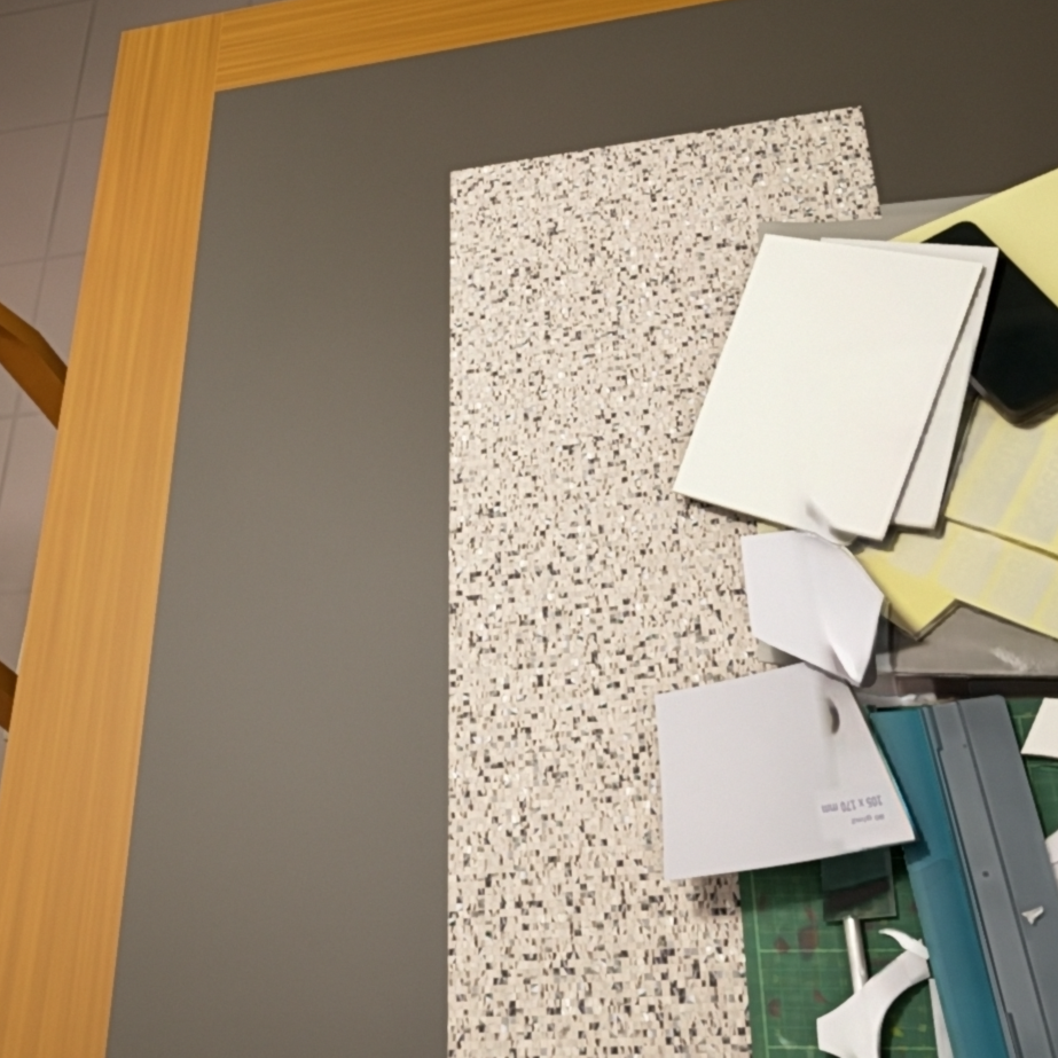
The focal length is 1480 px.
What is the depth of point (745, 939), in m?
0.800
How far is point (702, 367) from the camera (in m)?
0.989
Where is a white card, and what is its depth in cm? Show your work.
Location: (792, 801)
Edge pixels: (661, 786), (880, 748)
Apparent size = √((880 − 661)² + (786 − 748)²) = 222 px
Actual size ≈ 12.0 cm
Depth = focal length × actual size / apparent size = 1480 × 12.0 / 222 = 80.0 cm
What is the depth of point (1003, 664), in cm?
83.5
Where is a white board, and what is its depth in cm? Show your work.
Location: (849, 332)
Edge pixels: (726, 341), (928, 414)
Apparent size = √((928 − 726)² + (414 − 341)²) = 215 px
Actual size ≈ 13.6 cm
Depth = focal length × actual size / apparent size = 1480 × 13.6 / 215 = 93.6 cm
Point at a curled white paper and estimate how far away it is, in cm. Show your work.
Location: (819, 579)
Edge pixels: (744, 565), (876, 629)
Apparent size = √((876 − 744)² + (629 − 565)²) = 147 px
Actual size ≈ 8.5 cm
Depth = focal length × actual size / apparent size = 1480 × 8.5 / 147 = 85.6 cm
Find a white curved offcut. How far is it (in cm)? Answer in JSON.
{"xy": [844, 1035], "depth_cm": 75.7}
